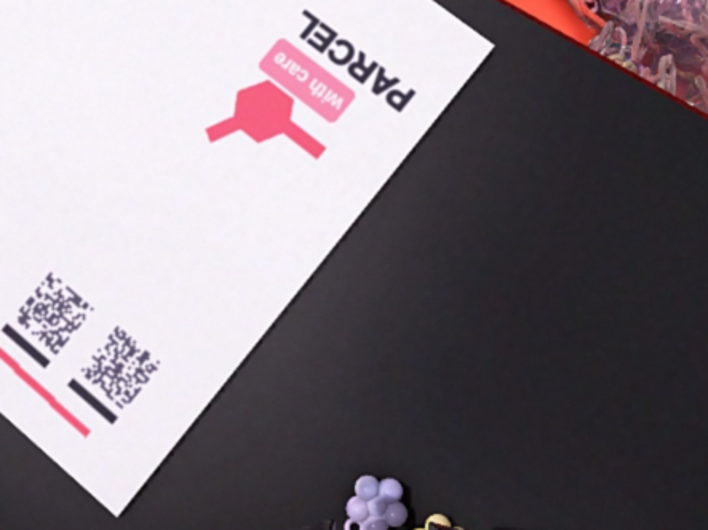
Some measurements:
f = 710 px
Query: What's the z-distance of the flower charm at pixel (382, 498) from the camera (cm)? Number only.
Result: 26.7
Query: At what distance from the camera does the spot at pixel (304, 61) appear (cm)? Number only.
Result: 28.4
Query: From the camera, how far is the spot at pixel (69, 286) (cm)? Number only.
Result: 27.7
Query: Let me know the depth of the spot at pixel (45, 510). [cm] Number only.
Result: 27.3
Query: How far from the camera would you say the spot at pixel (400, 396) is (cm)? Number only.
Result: 27.8
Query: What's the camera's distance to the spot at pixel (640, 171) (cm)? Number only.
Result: 28.5
